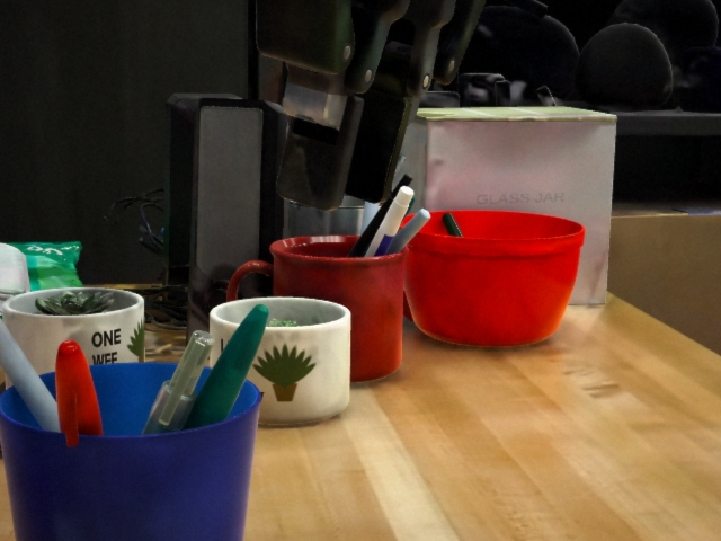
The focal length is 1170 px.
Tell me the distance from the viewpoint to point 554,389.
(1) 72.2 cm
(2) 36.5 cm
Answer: 1
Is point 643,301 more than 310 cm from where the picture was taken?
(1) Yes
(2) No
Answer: 2
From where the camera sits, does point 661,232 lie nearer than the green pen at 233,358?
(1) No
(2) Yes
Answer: 1
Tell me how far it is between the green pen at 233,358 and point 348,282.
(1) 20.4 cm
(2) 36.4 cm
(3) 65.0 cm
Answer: 2
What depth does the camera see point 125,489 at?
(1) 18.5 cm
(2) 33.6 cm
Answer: 2
